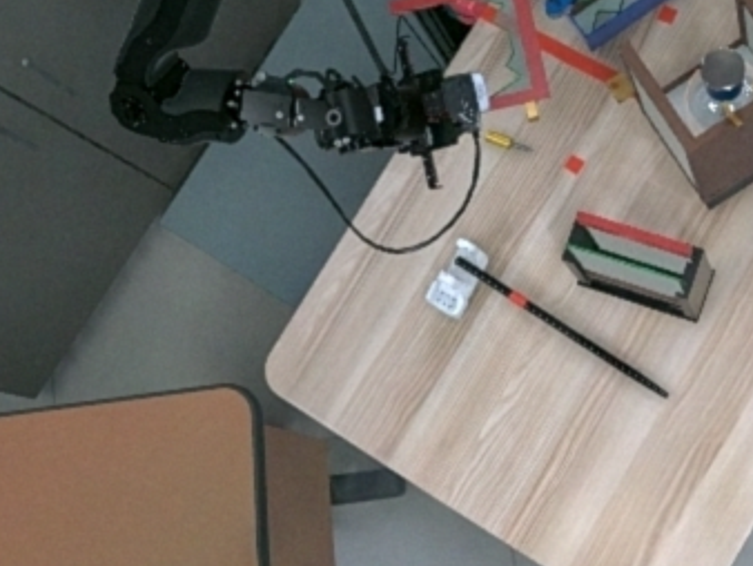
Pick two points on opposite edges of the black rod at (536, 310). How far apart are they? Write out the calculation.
Real size ≈ 29.6 cm
Edges: (456, 258), (668, 396)
Size in the image = √((668 − 456)² + (396 − 258)²) = 253 px
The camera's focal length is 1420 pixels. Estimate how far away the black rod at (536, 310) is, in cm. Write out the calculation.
Distance = focal length × real size ÷ size in the image = 1420 × 29.6 ÷ 253 = 166.1 cm
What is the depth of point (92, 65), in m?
2.167
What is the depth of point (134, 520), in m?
1.703
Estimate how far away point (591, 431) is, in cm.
163.7
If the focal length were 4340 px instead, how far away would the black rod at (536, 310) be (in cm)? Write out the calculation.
Distance = focal length × real size ÷ size in the image = 4340 × 29.6 ÷ 253 = 507.8 cm
